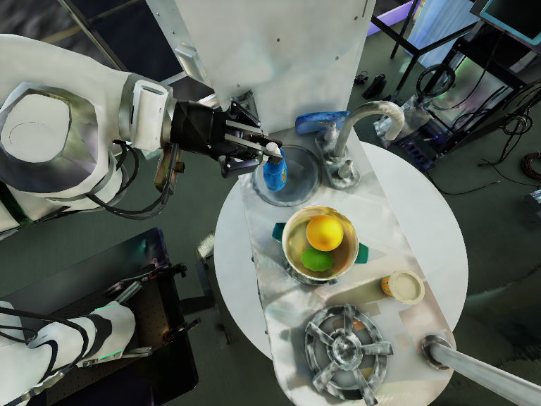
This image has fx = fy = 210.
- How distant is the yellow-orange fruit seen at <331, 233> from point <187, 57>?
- 663mm
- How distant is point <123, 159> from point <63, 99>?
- 92mm
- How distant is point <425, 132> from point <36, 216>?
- 2103mm
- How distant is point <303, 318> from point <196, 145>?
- 346mm
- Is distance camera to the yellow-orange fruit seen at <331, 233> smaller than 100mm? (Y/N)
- N
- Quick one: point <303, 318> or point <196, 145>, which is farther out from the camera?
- point <303, 318>
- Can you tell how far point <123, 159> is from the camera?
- 289mm
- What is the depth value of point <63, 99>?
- 207mm
